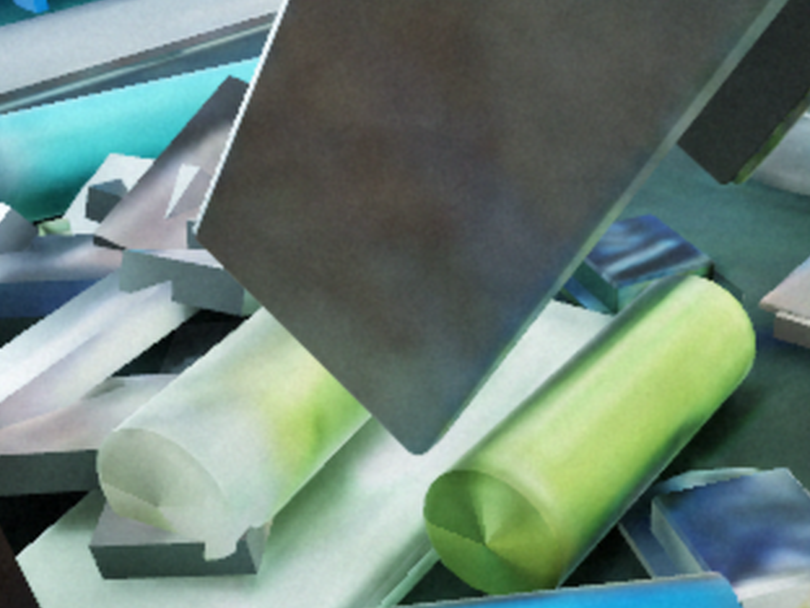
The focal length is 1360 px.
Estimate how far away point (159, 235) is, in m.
0.188
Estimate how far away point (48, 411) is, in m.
0.153
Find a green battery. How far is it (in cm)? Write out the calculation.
Location: (647, 391)
Edge pixels: (542, 384), (646, 488)
Span in pixels = √((646 - 542)² + (488 - 384)²) = 147 px
True span ≈ 1.6 cm
Distance = focal length × true span / span in pixels = 1360 × 1.6 / 147 = 14.8 cm
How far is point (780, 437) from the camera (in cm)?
16.5
